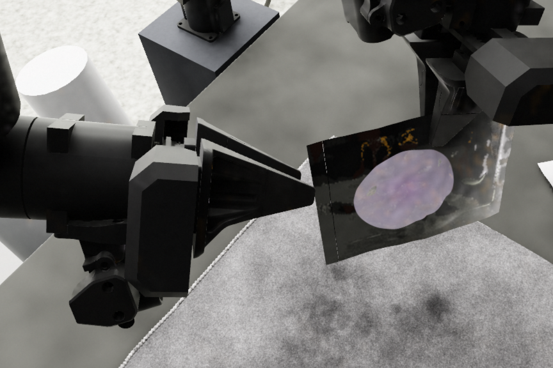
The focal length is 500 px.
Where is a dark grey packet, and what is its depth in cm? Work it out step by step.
Location: (397, 209)
Endpoints: (330, 201), (508, 157)
Size in pixels = √((508 − 330)² + (201 − 157)²) = 183 px
Real size ≈ 14.6 cm
Depth = focal length × real size ÷ size in pixels = 500 × 14.6 ÷ 183 = 39.9 cm
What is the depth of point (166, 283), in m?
0.216
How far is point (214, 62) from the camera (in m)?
0.654
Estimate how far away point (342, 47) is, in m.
0.654
